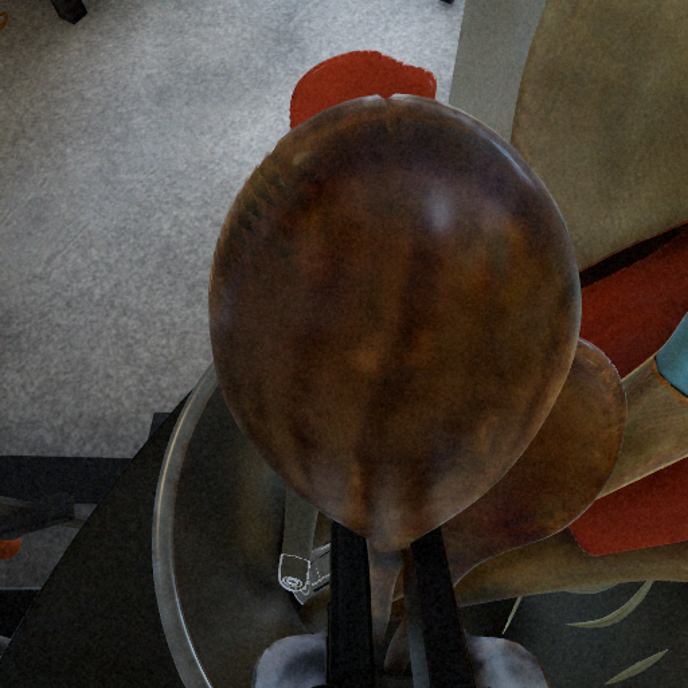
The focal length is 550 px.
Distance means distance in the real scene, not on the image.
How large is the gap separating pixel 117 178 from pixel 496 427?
1474 millimetres

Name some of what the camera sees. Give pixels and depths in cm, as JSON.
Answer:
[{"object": "wooden spoon", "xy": [426, 292], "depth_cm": 4.8}]

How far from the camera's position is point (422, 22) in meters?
1.54

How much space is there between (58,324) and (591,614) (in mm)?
1239

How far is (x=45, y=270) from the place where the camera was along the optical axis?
1255mm

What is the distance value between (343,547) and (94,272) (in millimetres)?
1290

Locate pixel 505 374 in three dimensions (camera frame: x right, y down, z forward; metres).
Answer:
(0.016, 0.003, 0.055)

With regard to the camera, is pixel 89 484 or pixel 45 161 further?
pixel 45 161

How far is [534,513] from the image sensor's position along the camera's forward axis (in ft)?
0.37

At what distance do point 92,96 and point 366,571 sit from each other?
5.514 feet

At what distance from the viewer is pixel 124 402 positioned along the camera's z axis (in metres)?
1.12

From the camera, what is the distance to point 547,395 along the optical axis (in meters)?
0.07

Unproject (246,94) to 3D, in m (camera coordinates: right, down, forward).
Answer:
(-0.256, -0.656, 1.449)

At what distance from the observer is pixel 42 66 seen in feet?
4.99

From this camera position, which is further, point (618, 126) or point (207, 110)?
point (207, 110)

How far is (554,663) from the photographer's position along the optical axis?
19.2 cm

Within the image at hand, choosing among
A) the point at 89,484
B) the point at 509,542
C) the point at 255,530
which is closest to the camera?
the point at 509,542

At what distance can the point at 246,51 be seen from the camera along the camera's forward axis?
59.65 inches
